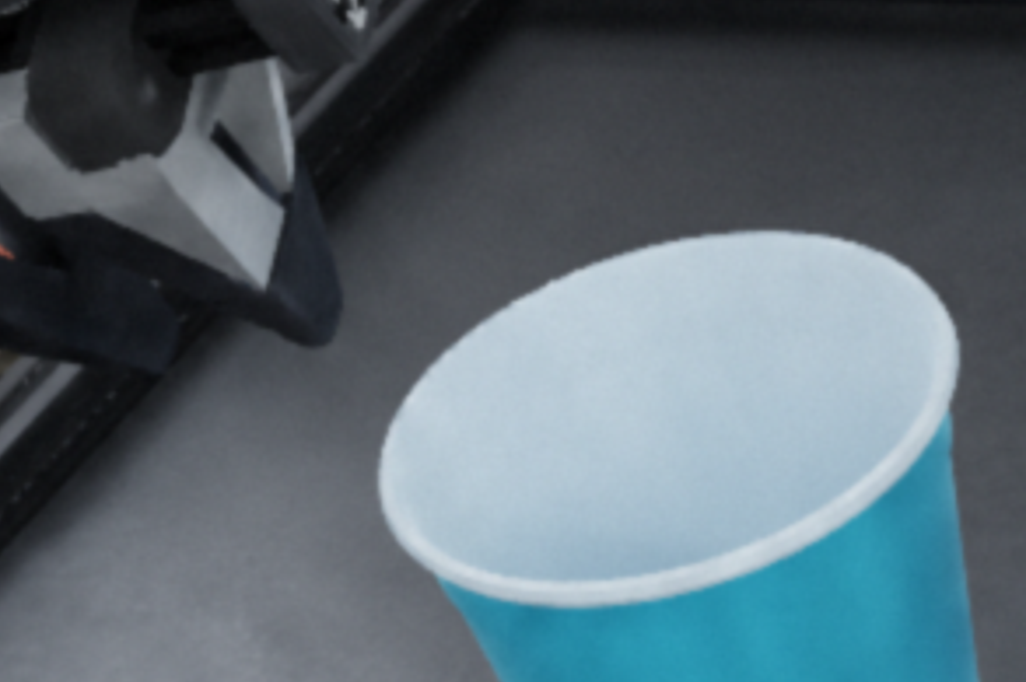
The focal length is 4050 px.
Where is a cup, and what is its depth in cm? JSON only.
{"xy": [754, 456], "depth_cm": 69.7}
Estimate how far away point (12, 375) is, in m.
0.907
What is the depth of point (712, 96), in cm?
95.2
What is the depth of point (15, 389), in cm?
90.3
